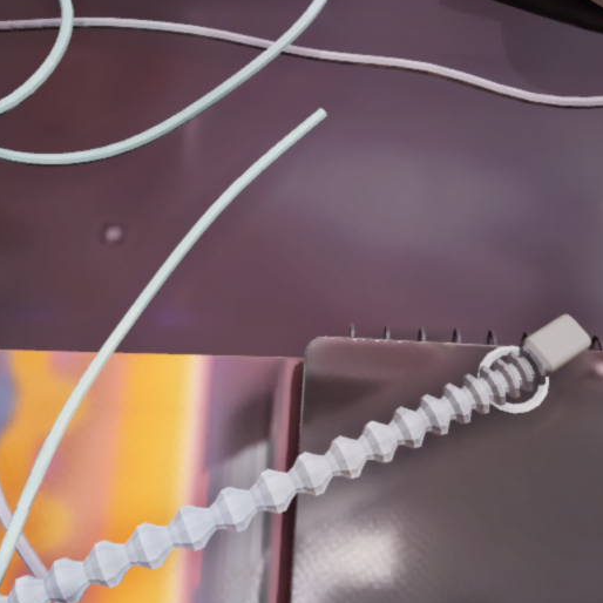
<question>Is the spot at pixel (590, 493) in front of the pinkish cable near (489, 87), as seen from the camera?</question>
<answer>Yes.</answer>
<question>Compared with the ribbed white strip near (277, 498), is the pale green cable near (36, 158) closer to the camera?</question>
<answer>No.</answer>
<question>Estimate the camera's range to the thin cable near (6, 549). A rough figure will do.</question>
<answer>Approximately 18 cm.</answer>
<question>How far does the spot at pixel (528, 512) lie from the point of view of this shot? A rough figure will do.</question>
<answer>Approximately 18 cm.</answer>
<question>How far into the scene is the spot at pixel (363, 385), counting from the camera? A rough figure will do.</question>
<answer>Approximately 19 cm.</answer>
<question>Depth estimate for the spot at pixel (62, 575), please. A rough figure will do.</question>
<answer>Approximately 16 cm.</answer>
